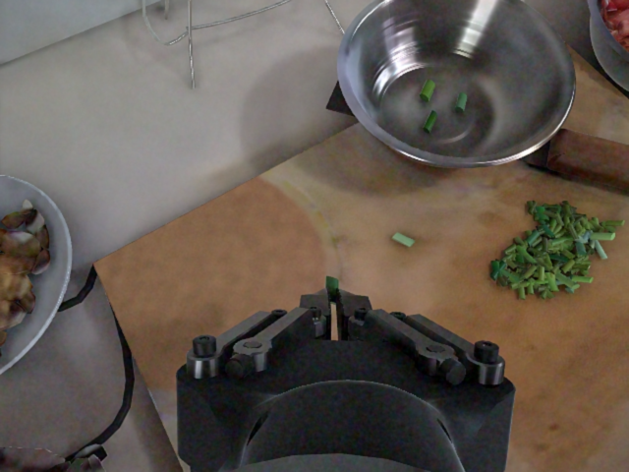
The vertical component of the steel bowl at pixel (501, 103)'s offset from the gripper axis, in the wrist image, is eleven centimetres up.
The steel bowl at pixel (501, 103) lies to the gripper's right.
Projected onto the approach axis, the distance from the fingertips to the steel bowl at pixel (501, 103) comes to fifteen centimetres.
